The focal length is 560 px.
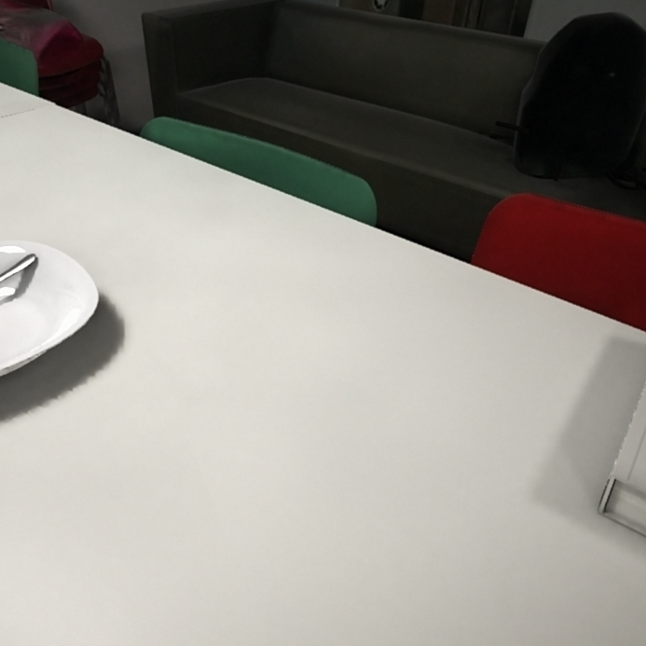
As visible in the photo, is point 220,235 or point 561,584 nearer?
point 561,584

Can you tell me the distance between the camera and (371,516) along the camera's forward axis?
0.397 meters

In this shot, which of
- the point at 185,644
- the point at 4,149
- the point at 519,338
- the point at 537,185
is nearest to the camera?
the point at 185,644

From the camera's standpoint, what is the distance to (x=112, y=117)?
218.7cm

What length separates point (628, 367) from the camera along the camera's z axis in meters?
0.540

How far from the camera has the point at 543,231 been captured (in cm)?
77.0

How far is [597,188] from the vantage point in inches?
67.14

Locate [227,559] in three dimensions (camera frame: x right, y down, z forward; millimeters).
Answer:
(-63, 156, 366)

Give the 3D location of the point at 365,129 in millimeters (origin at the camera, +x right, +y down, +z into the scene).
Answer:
(149, -673, 1952)

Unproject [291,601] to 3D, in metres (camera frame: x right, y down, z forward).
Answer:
(-0.020, 0.174, 0.347)

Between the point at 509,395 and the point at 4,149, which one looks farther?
the point at 4,149

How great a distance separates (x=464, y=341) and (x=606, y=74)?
1.504m

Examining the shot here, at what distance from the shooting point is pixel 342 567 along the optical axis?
36.6 cm

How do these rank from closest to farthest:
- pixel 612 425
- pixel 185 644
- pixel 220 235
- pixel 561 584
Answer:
pixel 185 644, pixel 561 584, pixel 612 425, pixel 220 235

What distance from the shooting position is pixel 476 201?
1.684 meters

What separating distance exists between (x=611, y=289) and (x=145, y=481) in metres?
0.652

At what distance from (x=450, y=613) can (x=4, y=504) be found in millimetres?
311

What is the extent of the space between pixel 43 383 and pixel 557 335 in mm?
493

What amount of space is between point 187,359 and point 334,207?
15.38 inches

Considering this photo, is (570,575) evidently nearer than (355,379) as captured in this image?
Yes

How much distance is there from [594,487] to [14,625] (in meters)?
0.405

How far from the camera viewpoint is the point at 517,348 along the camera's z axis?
55.4 cm

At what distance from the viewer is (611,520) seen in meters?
0.405
